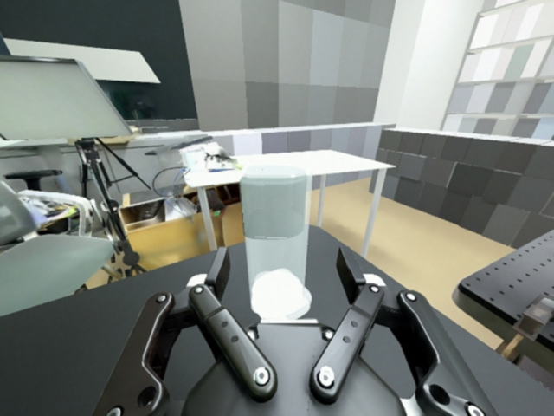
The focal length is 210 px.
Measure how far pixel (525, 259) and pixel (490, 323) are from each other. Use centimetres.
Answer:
18.8 cm
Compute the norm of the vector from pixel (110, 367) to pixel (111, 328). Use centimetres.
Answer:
5.7 cm
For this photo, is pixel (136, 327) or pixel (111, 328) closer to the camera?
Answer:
pixel (136, 327)
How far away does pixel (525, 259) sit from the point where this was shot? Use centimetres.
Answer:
38.9 cm
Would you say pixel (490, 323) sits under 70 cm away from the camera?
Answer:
yes
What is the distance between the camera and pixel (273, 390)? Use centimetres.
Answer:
7.4 cm
